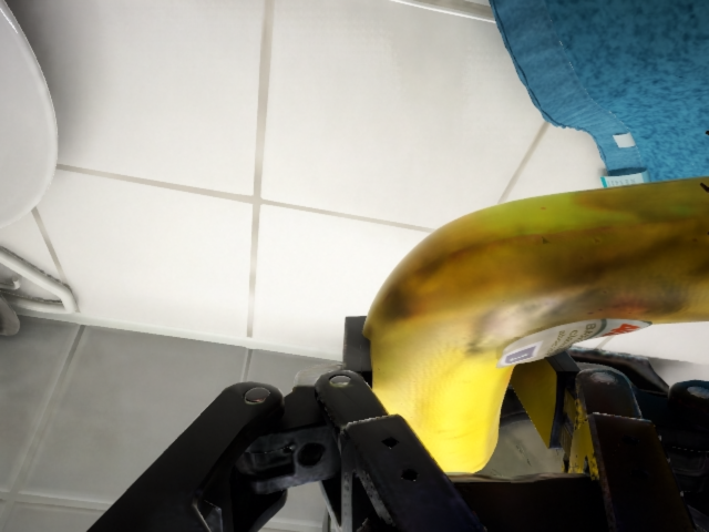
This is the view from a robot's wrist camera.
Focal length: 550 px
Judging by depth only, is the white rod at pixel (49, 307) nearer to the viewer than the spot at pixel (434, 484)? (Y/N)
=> N
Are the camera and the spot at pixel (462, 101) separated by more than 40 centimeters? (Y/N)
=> N
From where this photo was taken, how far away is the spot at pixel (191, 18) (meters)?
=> The spot at pixel (191, 18) sits about 0.193 meters away.
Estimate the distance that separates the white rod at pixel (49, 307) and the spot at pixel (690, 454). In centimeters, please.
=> My estimate is 35.0 centimeters.
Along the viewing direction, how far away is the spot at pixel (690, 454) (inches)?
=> Estimated at 4.7 inches.
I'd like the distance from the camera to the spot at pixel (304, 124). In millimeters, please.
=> It's roughly 226 millimeters from the lens.
